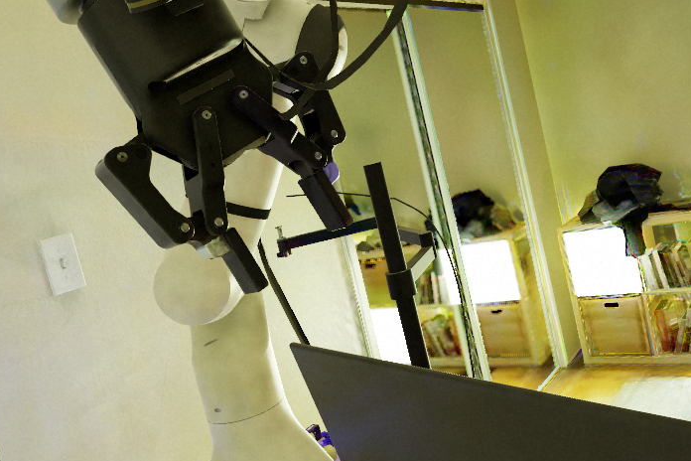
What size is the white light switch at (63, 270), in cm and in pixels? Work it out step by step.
Physical span ≈ 12.5 cm
Endpoints: (54, 236), (69, 290)
Span in the image = √((69 - 54)² + (290 - 236)²) = 56 px
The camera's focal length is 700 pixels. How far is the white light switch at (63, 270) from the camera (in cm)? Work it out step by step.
Depth = focal length · physical span / span in the image = 700 · 12.5 / 56 = 156.2 cm
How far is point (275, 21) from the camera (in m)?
0.784
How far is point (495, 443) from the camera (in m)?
0.382
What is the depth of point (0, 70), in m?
1.484
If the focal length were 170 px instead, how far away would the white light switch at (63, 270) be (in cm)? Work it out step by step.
Depth = focal length · physical span / span in the image = 170 · 12.5 / 56 = 37.9 cm
